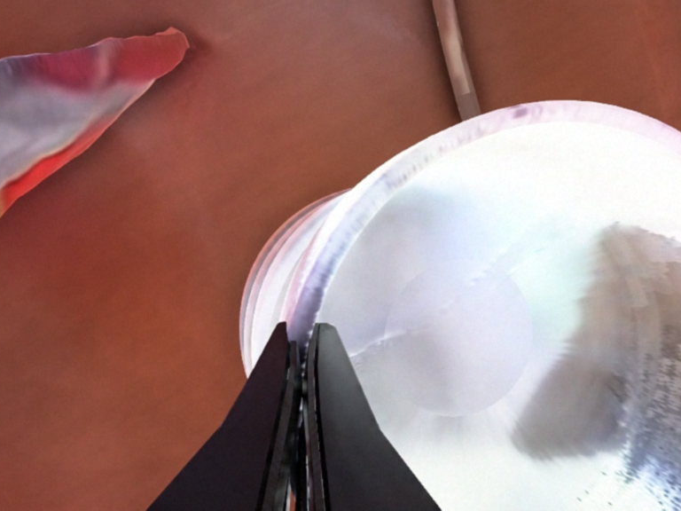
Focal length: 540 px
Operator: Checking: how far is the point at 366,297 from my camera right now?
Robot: roughly 146mm
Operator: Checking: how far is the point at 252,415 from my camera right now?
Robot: roughly 74mm
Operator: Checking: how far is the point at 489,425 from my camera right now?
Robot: roughly 159mm
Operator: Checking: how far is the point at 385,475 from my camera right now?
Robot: roughly 64mm
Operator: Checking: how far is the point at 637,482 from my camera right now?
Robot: roughly 145mm
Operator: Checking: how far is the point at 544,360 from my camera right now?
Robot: roughly 161mm
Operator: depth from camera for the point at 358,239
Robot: roughly 141mm
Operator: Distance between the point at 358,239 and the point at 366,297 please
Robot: roughly 16mm
